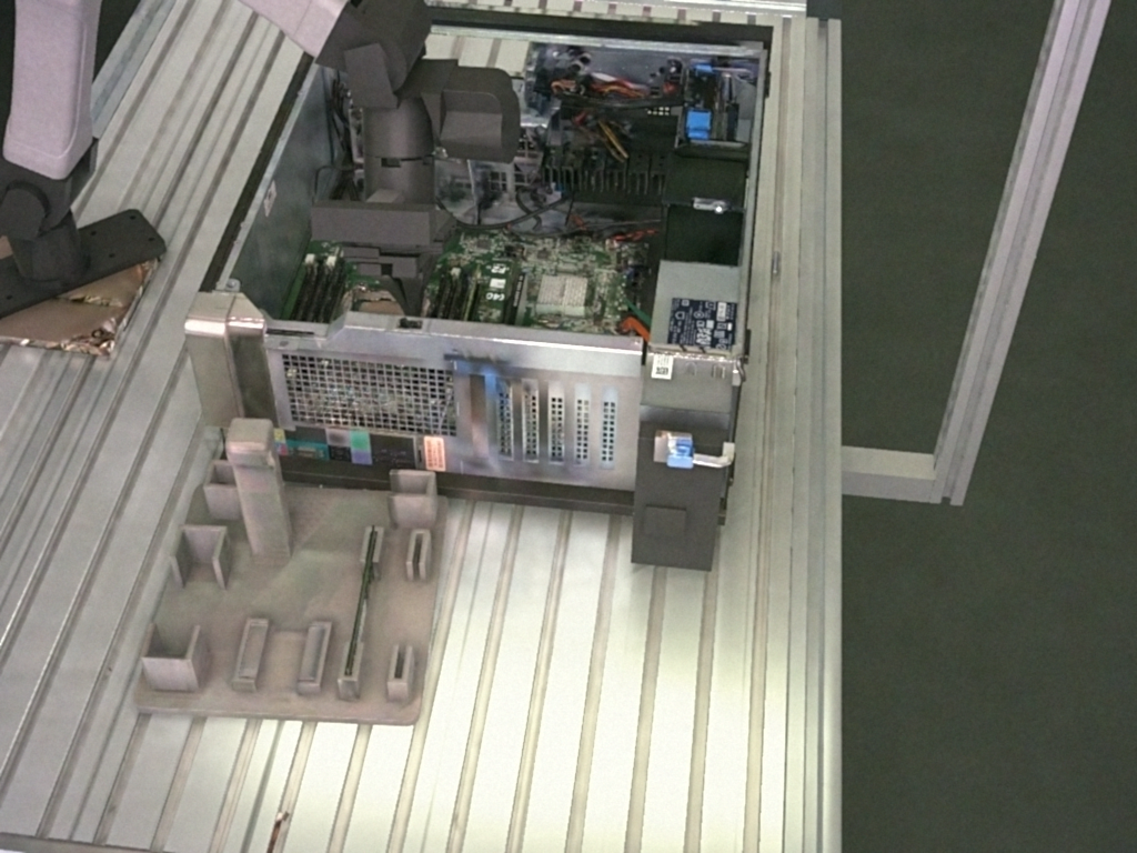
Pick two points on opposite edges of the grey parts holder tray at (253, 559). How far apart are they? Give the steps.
Physical size: about 20.3 cm
Edges: (171, 561), (436, 598)
Size in pixels = sqrt((436 - 171)^2 + (598 - 561)^2) = 268 px
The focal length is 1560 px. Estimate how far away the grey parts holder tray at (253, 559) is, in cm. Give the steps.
Distance = focal length * physical size / size in pixels = 1560 * 20.3 / 268 = 118.2 cm
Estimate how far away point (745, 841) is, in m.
1.076
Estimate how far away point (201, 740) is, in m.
1.116
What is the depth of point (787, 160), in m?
1.599
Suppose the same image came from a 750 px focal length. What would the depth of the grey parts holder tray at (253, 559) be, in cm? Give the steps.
Distance = focal length * physical size / size in pixels = 750 * 20.3 / 268 = 56.8 cm
